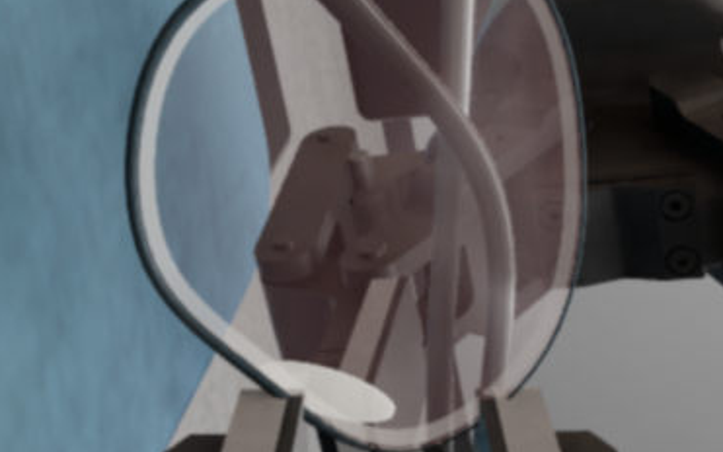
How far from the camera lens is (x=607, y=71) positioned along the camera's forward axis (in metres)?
0.323

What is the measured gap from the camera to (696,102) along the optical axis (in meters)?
0.287

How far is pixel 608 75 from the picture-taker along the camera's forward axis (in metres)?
0.322

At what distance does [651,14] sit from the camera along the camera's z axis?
12.46 inches

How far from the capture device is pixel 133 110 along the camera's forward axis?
152mm

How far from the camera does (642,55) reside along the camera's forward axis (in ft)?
1.053

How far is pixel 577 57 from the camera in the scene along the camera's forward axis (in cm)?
32.4

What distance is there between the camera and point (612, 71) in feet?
1.058

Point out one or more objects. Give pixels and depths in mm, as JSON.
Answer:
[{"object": "glasses", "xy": [427, 88], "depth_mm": 148}]
